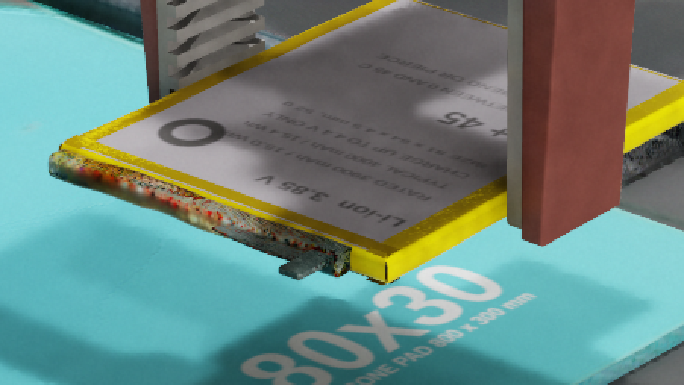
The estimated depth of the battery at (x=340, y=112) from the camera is 55.3 centimeters.
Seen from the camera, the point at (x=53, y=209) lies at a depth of 65.0 centimeters.
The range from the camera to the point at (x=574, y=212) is 52.9 centimeters.
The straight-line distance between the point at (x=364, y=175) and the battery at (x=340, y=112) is 2.3 centimeters.
